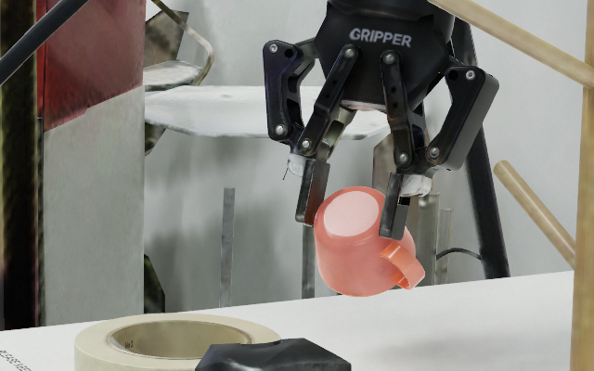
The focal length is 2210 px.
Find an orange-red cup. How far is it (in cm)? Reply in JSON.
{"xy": [358, 248], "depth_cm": 124.4}
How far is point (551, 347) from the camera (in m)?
1.33
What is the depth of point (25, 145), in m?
1.62
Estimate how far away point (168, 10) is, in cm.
254.5
